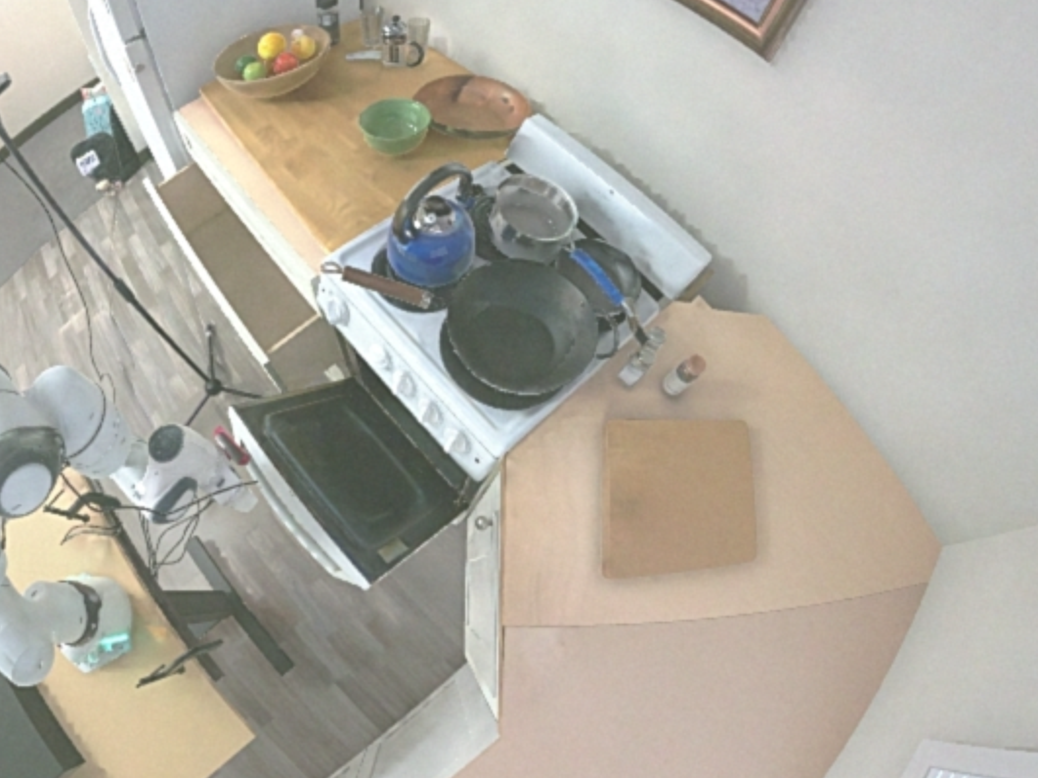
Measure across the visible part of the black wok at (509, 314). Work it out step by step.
Real size ~ 24.3 cm
Endpoints: (466, 275), (577, 376)
Size in the image = sqrt((577 - 466)**2 + (376 - 275)**2) = 150 px
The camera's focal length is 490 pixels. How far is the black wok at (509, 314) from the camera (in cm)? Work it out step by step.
Depth = focal length * real size / size in the image = 490 * 24.3 / 150 = 79.4 cm
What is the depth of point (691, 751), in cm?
67.5
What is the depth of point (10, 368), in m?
1.489
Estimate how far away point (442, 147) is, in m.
1.021
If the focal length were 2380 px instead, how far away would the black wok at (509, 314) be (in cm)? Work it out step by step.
Depth = focal length * real size / size in the image = 2380 * 24.3 / 150 = 385.6 cm
